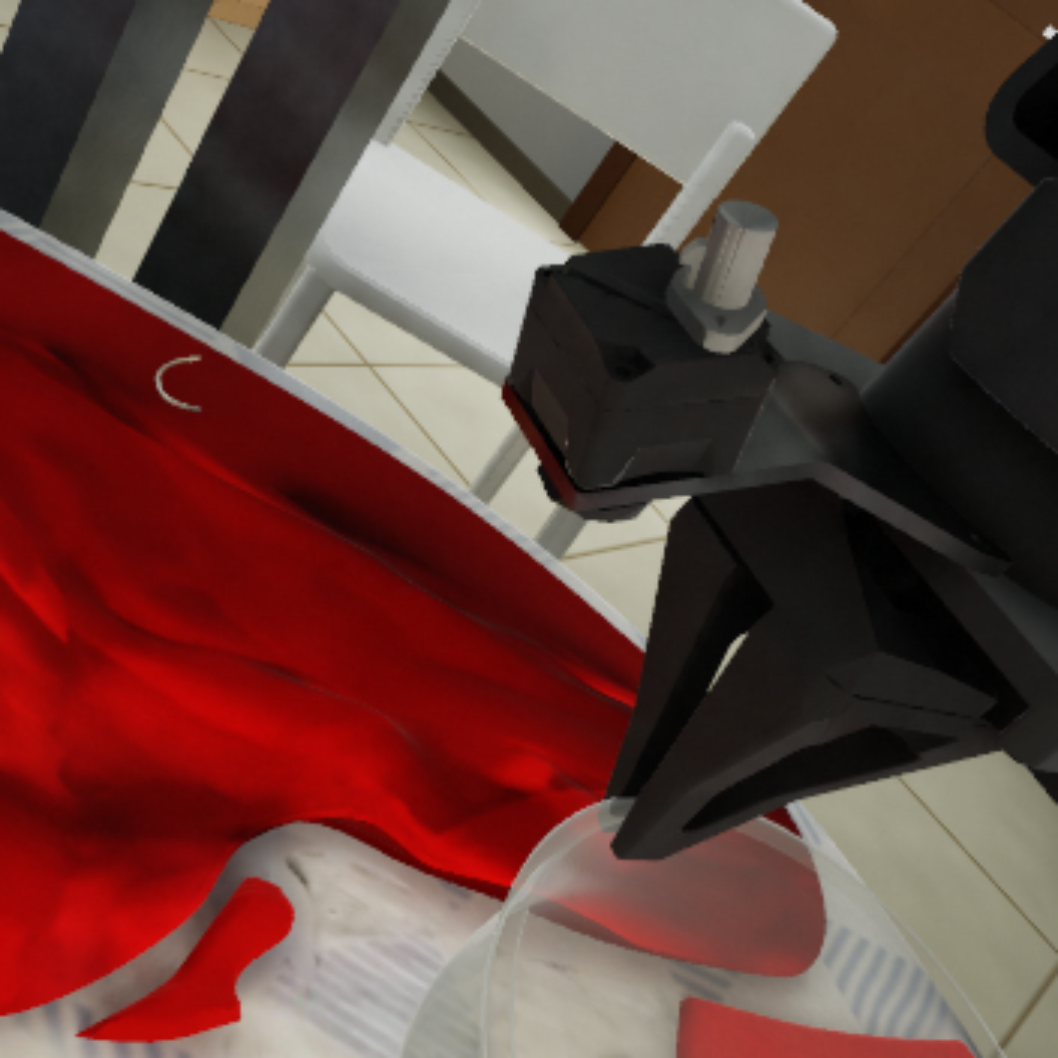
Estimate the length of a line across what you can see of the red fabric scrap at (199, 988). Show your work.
Actual size ≈ 4.6 cm
Edges: (141, 1042), (291, 904)
Size in the image = √((291 − 141)² + (1042 − 904)²) = 204 px
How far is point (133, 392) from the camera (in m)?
0.40
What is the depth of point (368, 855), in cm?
32.8
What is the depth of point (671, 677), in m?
0.24
